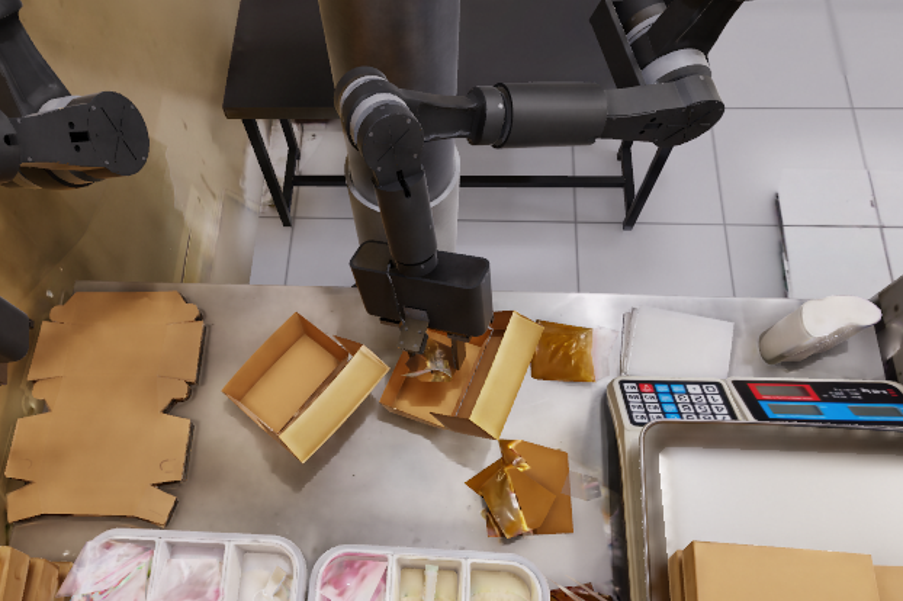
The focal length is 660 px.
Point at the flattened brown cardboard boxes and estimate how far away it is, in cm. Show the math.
Pixel: (116, 456)
Opposite edges: (89, 513), (119, 291)
Span in the image = sqrt((119 - 89)^2 + (513 - 291)^2) = 224 px
Real span ≈ 30.1 cm
Depth = focal length * real span / span in the image = 660 * 30.1 / 224 = 88.7 cm
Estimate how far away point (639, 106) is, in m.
0.657
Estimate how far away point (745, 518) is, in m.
0.670
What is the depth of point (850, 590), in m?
0.544
